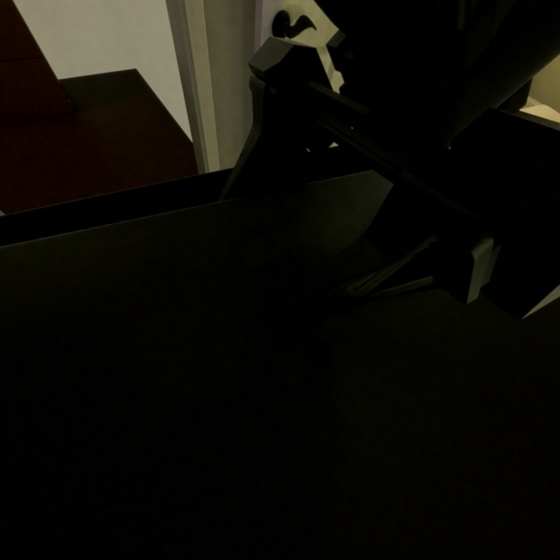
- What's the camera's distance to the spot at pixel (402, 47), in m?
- 0.082m
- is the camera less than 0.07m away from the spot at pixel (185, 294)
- no
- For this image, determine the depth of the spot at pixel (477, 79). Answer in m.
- 0.087m
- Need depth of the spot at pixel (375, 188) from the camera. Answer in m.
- 0.174m
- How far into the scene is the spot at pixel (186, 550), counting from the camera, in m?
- 0.080m
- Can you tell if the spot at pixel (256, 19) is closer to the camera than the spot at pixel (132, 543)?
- no
